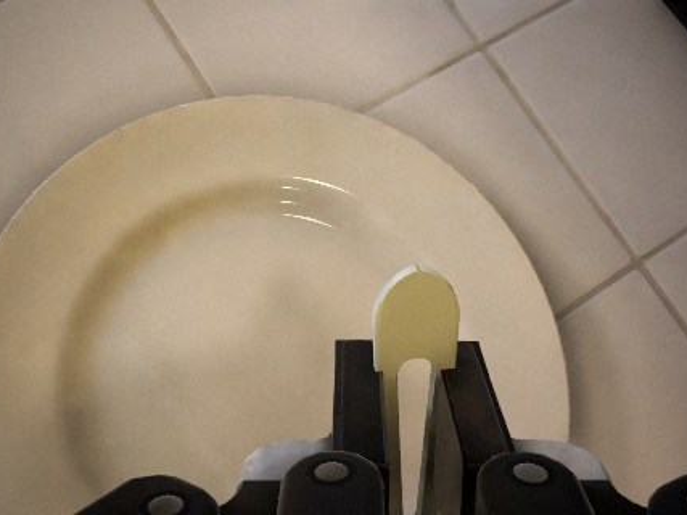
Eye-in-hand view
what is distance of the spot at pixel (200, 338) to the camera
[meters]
approximately 0.334 m
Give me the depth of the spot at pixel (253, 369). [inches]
approximately 13.2 in
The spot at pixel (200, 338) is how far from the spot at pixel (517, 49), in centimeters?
approximately 18.5 cm
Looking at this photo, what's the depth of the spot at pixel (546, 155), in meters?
approximately 0.388 m
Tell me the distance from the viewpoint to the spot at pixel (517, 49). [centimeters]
approximately 40.1 cm
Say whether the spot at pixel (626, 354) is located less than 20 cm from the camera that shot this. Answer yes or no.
no
